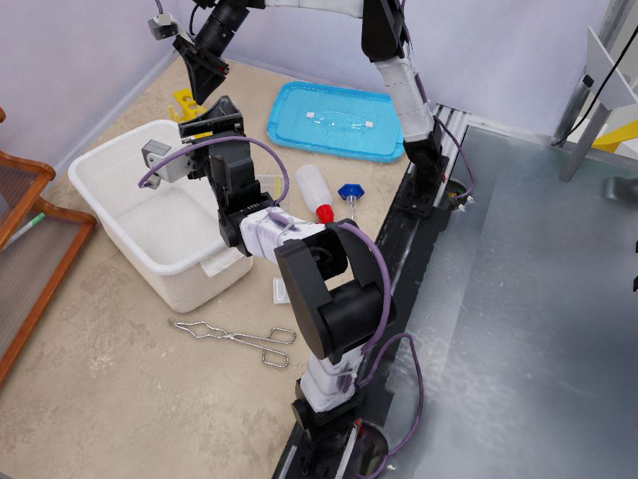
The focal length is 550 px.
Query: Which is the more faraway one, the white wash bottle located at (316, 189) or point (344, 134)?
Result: point (344, 134)
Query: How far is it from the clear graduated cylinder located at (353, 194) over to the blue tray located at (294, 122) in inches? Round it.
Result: 11
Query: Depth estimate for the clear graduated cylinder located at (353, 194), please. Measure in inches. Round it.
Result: 47
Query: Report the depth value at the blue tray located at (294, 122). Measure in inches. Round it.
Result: 53
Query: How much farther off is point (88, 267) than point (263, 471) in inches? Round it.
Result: 8
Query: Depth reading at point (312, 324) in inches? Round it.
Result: 22
